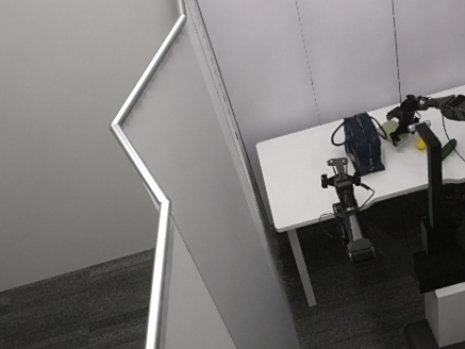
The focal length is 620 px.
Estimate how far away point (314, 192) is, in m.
2.77
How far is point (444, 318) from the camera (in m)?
2.59
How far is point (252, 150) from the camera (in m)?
3.19
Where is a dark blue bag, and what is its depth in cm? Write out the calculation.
Position in the image: (358, 130)
Endpoints: (343, 119), (384, 165)
Apparent span = sqrt((384 - 343)^2 + (165 - 119)^2) = 62 px
True span: about 27.0 cm
Distance = focal length * true span / apparent span = 620 * 27.0 / 62 = 270.0 cm
